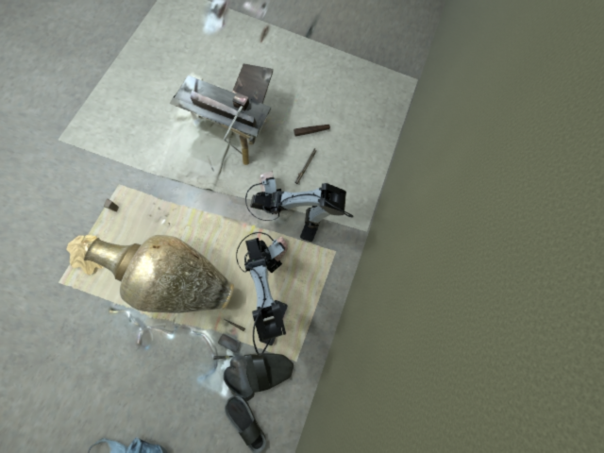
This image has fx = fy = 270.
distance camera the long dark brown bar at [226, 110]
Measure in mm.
Approximately 1189 millimetres
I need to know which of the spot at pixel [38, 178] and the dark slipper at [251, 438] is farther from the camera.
The spot at pixel [38, 178]
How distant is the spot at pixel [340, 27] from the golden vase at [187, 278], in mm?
Approximately 1790 millimetres
